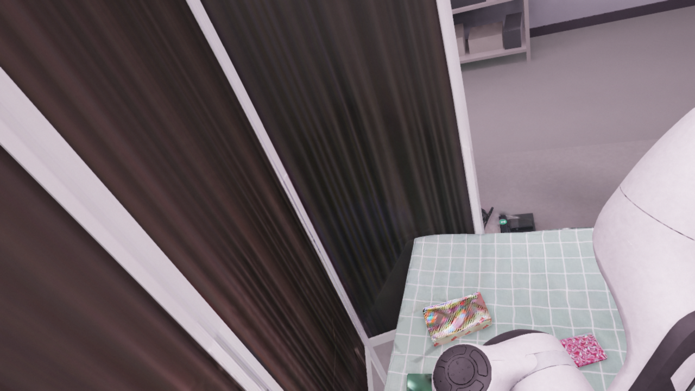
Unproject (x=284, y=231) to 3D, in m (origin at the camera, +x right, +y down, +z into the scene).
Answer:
(-0.147, 0.083, 0.952)

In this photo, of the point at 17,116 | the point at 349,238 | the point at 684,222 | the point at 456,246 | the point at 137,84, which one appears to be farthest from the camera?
the point at 349,238

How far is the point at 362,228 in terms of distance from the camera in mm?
1168

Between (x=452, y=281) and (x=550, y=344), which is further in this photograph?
(x=452, y=281)

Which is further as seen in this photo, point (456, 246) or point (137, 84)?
point (456, 246)

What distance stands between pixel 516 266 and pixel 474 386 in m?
0.62

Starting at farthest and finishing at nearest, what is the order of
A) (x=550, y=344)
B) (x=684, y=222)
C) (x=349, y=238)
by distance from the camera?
(x=349, y=238), (x=550, y=344), (x=684, y=222)

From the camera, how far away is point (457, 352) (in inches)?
19.33

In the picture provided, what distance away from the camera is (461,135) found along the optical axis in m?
1.03

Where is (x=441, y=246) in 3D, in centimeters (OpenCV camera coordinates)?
(25.7, 14.1, 111.6)

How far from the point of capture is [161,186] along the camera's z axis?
0.55 metres

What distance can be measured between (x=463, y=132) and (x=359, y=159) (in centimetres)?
27.2

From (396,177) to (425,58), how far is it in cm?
31.4

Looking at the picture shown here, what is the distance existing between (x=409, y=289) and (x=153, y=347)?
0.68 metres

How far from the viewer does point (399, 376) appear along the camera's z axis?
88.5 cm

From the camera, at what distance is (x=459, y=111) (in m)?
0.99

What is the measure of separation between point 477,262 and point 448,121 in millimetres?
368

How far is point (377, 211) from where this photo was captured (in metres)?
1.14

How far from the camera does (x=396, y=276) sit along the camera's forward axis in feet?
4.29

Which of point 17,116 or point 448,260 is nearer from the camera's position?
point 17,116

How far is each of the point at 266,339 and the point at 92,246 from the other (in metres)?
0.39

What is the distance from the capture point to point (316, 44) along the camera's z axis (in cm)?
85.4

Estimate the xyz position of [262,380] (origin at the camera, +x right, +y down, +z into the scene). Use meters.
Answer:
(-0.137, 0.299, 0.656)
